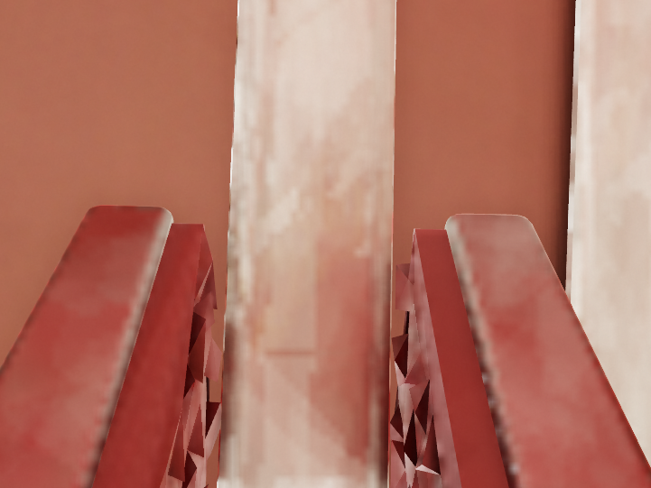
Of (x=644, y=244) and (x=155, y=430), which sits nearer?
(x=155, y=430)

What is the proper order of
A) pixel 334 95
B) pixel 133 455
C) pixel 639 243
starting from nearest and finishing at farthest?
pixel 133 455 < pixel 334 95 < pixel 639 243

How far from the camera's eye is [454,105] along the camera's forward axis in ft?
0.48

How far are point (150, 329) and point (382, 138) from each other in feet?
0.09

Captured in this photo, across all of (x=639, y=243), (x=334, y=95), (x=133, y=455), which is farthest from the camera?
(x=639, y=243)

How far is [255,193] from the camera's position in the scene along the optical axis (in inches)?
2.98

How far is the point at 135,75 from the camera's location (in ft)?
0.48

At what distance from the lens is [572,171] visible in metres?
0.14

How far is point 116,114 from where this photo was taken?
5.75 inches

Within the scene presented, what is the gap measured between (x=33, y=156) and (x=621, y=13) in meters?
0.08

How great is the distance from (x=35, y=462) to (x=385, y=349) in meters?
0.03

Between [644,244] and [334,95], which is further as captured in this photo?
[644,244]

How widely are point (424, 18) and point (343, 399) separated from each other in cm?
8.7

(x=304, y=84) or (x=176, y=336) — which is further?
(x=304, y=84)

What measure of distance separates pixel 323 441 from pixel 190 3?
0.296 ft

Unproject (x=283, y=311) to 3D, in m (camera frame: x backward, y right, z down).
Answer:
(-0.074, -0.003, 0.005)

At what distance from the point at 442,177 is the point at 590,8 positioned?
0.093 feet

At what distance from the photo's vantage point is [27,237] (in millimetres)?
143

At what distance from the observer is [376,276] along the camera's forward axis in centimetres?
7.5

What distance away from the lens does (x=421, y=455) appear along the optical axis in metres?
0.05

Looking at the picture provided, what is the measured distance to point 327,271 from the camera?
75mm

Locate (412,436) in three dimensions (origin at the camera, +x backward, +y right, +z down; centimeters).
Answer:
(-6.2, 0.5, 1.1)

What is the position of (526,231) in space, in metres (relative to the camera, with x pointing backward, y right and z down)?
(-0.068, 0.012, -0.001)
